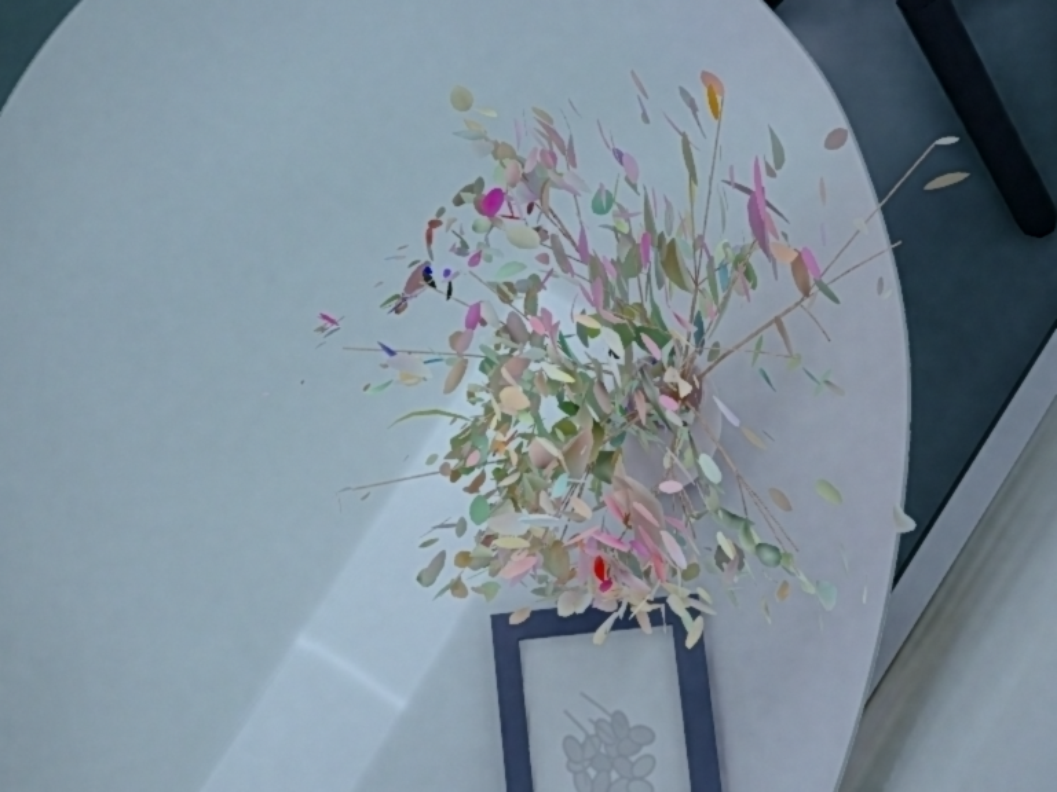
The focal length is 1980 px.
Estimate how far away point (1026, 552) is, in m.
1.174
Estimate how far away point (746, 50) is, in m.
1.174
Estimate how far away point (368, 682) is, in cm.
109.2
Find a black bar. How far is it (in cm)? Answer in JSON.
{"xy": [969, 103], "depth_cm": 180.3}
